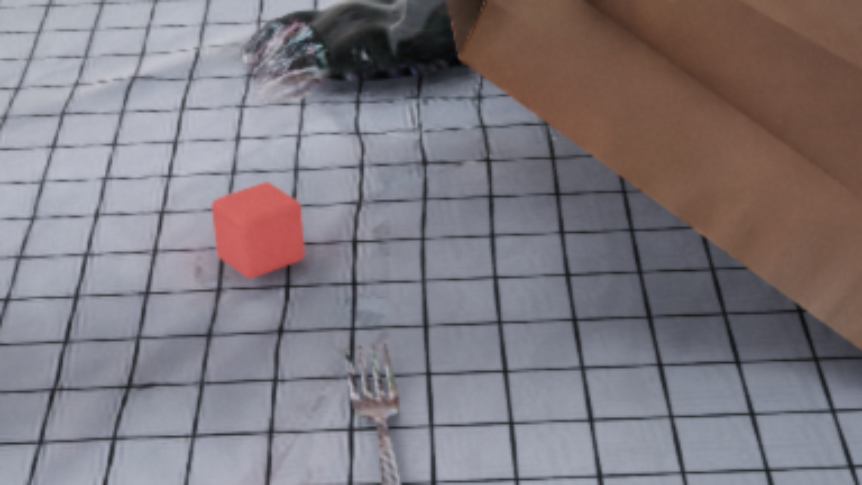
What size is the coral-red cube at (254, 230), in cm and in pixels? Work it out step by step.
Real size ≈ 5.1 cm
Opposite edges: (215, 244), (300, 216)
Size in pixels = √((300 - 215)² + (244 - 216)²) = 89 px
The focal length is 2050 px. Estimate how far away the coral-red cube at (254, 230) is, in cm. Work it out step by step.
Depth = focal length × real size / size in pixels = 2050 × 5.1 / 89 = 117.5 cm
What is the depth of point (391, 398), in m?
1.006
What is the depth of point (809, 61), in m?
0.888
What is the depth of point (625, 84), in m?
0.918
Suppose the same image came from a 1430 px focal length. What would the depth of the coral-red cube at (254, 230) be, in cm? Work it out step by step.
Depth = focal length × real size / size in pixels = 1430 × 5.1 / 89 = 81.9 cm
